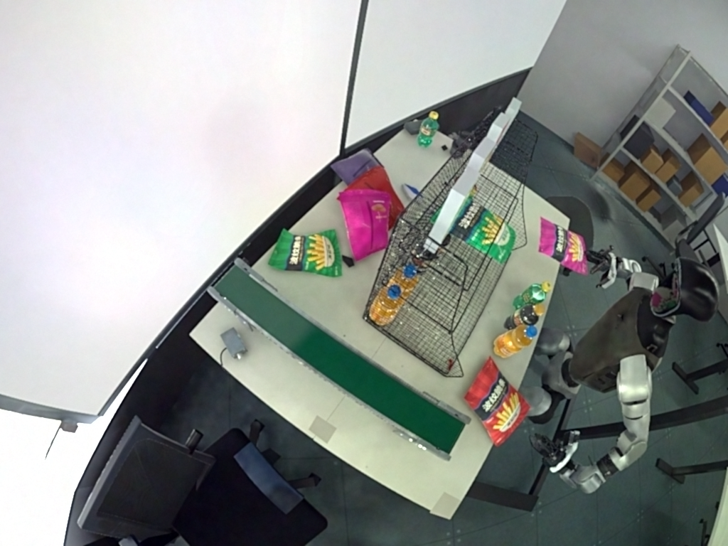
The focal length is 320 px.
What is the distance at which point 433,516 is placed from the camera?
1191 millimetres

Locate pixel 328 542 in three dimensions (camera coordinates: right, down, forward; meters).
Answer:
(-0.164, 1.236, 1.076)

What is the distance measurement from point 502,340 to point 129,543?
119.0cm

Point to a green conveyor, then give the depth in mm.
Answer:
(243, 299), 704 mm

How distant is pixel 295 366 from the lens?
2.373ft

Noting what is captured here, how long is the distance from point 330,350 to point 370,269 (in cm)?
28.0

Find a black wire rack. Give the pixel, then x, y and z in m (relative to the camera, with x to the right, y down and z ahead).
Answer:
(446,276), at (0.130, 0.006, 0.490)

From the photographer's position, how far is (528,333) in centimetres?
68.4

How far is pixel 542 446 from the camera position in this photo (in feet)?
2.03

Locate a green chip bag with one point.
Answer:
(320, 257)

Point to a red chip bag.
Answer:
(505,404)

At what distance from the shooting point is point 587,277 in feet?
6.61

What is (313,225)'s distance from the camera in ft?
3.00

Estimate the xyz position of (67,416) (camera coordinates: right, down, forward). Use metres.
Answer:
(-0.932, 0.450, 0.608)

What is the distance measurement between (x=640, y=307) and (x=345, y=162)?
0.92 m

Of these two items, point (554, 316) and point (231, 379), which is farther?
point (554, 316)

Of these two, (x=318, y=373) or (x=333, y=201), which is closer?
(x=318, y=373)

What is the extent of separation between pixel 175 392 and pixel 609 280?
1761mm

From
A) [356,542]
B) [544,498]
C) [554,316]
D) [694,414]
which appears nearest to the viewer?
[694,414]

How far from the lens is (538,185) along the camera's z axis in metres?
2.40

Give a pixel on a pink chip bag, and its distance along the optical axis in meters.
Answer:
(554, 235), 0.770 meters

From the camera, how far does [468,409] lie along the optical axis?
73.0cm
